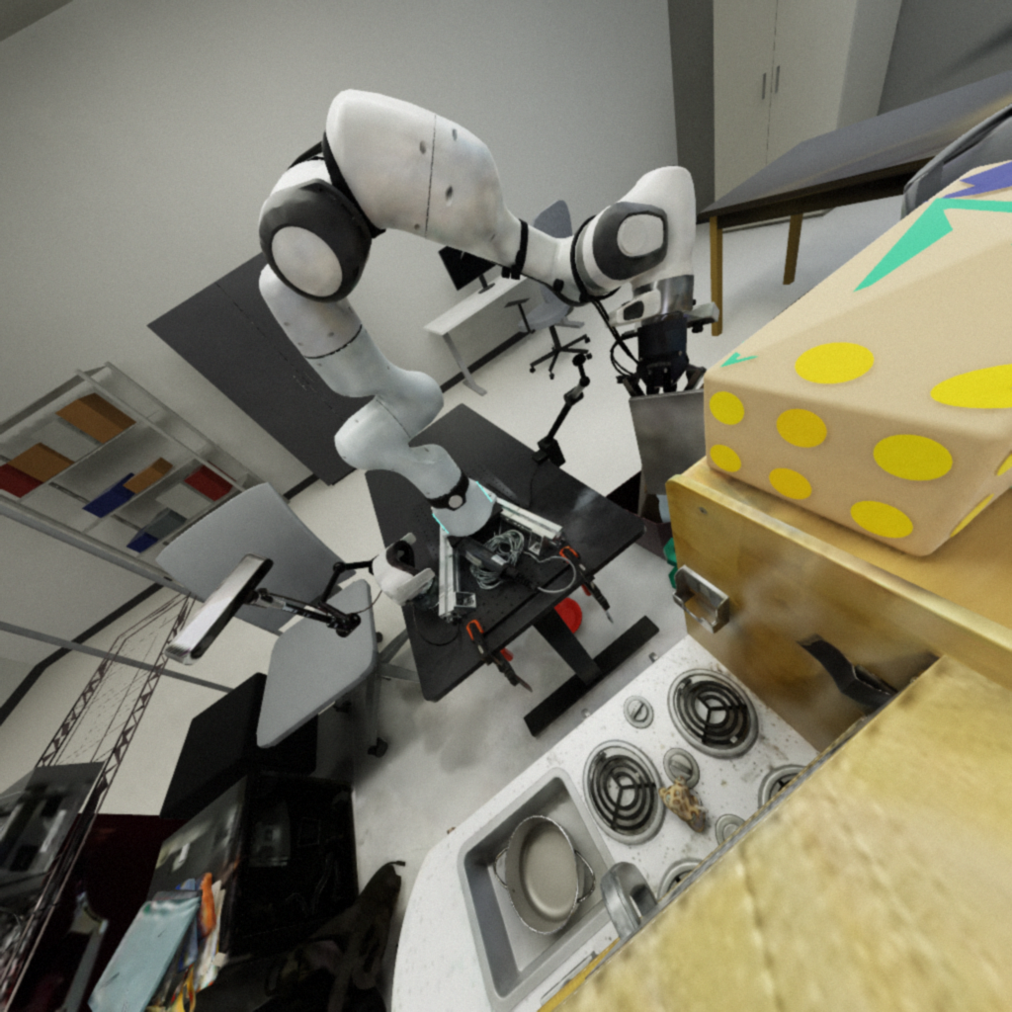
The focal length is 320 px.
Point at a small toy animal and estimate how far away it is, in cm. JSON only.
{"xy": [688, 810], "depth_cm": 47.7}
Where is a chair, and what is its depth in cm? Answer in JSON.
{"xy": [301, 694], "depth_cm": 110.1}
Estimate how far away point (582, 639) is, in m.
1.306
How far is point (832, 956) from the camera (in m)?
0.165
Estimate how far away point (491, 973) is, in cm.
47.8
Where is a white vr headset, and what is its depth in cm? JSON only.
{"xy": [402, 573], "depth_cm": 71.6}
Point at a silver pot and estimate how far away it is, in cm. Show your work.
Location: (549, 901)
Edges: (508, 895), (579, 851)
Span in the image = √((579 - 508)² + (895 - 851)²) = 84 px
Physical span ≈ 13.7 cm
Depth = focal length · physical span / span in the image = 320 · 13.7 / 84 = 52.2 cm
